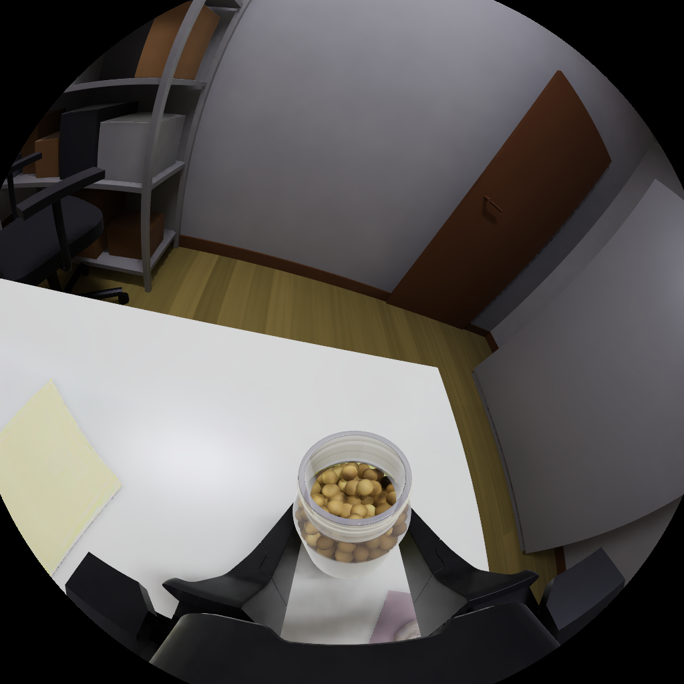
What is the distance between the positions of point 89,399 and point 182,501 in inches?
4.56

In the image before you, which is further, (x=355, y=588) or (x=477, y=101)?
(x=477, y=101)

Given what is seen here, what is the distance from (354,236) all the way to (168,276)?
3.444 ft

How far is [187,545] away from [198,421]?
0.101 meters

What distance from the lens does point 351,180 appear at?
1124mm

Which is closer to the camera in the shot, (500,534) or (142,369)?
(142,369)

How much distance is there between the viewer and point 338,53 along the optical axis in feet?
1.953

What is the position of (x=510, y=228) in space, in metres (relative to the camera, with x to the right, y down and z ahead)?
(1.112, -0.751, 1.332)

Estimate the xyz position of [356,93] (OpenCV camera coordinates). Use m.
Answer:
(0.064, -1.099, 0.765)

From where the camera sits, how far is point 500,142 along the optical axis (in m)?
0.914

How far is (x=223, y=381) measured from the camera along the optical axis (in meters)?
0.211

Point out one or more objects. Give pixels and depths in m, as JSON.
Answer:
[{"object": "clear jar", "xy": [336, 504], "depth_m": 0.080}, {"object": "yellow paper square", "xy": [80, 472], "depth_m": 0.101}]

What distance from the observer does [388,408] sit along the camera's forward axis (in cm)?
27.7

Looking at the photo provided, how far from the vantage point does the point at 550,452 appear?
3.441 ft

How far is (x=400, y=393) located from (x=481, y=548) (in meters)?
0.225

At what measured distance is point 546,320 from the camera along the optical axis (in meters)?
1.262

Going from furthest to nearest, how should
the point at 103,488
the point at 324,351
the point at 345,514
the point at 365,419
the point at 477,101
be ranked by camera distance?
the point at 477,101, the point at 324,351, the point at 365,419, the point at 103,488, the point at 345,514

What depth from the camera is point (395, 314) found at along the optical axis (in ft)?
5.821
